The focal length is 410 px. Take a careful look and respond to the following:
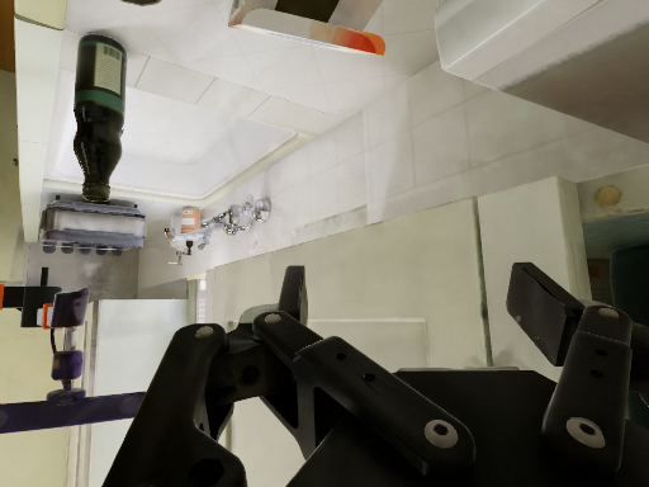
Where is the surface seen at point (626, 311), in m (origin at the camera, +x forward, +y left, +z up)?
(0.299, -0.221, -0.050)

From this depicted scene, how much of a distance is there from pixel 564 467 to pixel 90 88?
0.669m

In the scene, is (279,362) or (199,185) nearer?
(279,362)

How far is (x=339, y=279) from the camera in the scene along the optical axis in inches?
13.20

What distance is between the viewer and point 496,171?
0.574m

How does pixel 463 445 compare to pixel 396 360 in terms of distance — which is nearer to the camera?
pixel 463 445

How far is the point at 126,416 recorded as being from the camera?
46.8cm

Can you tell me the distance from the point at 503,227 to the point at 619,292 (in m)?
0.155

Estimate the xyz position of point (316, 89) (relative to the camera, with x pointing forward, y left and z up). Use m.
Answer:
(0.754, 0.015, 0.284)

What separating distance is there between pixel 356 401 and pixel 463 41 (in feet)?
0.727

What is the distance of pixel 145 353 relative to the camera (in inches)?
60.05

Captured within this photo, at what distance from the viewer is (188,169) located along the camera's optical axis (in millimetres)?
1477

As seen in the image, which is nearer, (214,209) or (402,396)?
(402,396)

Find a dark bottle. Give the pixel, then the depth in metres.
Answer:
[108, 123], 0.577 metres

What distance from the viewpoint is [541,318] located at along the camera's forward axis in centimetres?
13.8

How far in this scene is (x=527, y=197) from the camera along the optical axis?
0.214 metres

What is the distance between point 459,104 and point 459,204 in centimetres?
44.9

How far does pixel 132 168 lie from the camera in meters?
1.382
